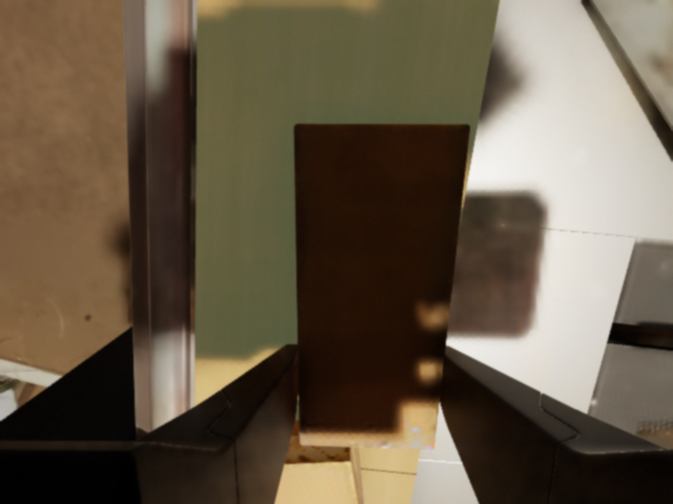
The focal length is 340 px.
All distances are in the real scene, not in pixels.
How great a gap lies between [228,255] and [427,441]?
92 mm

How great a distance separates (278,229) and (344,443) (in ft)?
0.245

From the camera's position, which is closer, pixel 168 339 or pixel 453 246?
pixel 453 246

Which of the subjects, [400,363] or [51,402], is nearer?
[400,363]

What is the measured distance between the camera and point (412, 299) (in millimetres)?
91

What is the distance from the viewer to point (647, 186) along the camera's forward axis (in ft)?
0.462

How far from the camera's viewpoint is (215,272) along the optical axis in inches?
5.17

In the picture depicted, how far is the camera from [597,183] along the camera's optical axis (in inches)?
5.54

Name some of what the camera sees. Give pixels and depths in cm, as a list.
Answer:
- dark brown wood block (385, 185): 8.5 cm

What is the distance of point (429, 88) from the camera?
11.7 cm

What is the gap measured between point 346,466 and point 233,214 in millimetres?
96

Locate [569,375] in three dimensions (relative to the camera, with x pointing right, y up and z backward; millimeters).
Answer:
(109, -58, -159)

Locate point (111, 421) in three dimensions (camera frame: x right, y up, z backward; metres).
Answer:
(-0.226, -0.171, -0.343)

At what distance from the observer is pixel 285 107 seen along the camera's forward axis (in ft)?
0.390

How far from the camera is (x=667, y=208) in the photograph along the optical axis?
14.3cm

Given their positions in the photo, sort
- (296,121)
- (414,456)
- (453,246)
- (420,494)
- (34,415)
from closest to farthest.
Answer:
(453,246)
(296,121)
(414,456)
(420,494)
(34,415)

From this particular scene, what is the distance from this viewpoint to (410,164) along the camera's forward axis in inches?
3.31

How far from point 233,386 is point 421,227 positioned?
58 mm
